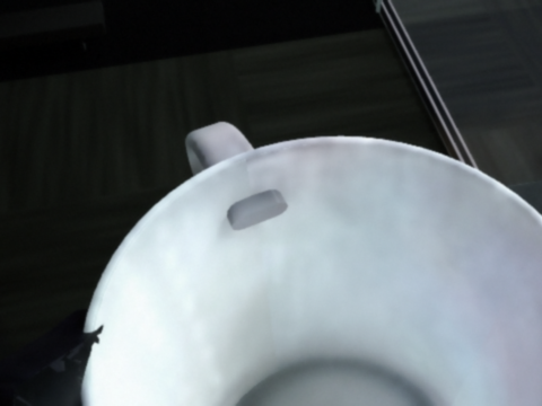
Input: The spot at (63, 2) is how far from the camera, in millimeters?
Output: about 1291 millimeters
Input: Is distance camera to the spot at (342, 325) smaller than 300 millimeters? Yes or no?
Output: yes
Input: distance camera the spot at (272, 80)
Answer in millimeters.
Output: about 1124 millimeters
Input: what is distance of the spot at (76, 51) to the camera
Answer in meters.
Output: about 1.184 meters
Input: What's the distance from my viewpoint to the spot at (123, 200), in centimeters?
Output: about 96.9 centimeters
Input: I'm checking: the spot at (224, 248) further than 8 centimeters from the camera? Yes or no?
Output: yes
